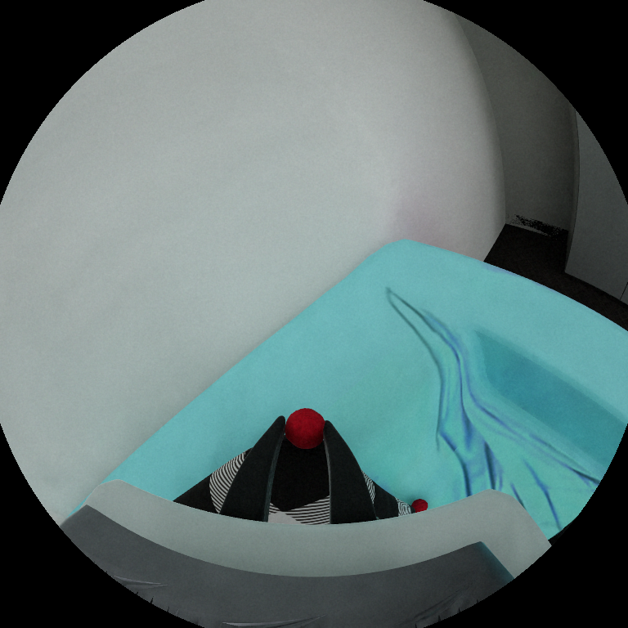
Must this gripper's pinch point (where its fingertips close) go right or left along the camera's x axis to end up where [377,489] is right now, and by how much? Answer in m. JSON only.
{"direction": "right", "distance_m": 0.080}

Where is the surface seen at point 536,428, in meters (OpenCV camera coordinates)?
(0.453, 0.232, 0.264)

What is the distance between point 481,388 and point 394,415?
248 mm

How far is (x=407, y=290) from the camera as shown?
1.431 feet

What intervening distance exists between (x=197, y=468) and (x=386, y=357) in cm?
40.5

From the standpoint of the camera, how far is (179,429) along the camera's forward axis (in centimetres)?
40.3

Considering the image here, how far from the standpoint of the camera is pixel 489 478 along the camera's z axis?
0.26 m

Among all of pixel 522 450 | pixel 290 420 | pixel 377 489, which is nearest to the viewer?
pixel 290 420

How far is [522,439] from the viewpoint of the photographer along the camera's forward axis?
0.27m

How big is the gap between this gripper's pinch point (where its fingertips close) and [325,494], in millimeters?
76

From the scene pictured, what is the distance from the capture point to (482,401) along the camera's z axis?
37.5 centimetres

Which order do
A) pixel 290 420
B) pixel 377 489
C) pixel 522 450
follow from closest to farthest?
pixel 290 420, pixel 377 489, pixel 522 450

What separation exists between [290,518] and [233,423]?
0.866 feet

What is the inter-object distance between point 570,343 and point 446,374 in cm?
23.9

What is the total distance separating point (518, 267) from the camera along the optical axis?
3.315 ft

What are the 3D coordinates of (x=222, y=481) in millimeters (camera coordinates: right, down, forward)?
(-87, 160, 166)

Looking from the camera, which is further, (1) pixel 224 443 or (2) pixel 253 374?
(2) pixel 253 374

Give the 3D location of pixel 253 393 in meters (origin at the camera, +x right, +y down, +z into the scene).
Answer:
(-0.115, 0.151, 0.406)

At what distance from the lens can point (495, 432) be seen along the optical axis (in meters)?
0.32

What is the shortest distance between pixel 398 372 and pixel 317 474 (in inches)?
8.85

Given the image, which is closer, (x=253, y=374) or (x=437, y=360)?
(x=437, y=360)

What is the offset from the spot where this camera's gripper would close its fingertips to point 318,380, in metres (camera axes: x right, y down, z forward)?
(0.015, 0.028, 0.210)

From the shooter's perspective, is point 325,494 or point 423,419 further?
point 423,419

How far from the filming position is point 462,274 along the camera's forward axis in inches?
15.59

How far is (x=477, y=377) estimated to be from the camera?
0.38m

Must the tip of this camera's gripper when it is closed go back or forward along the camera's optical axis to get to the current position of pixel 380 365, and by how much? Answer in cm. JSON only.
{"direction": "forward", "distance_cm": 18.7}

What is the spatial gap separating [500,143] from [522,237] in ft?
2.32
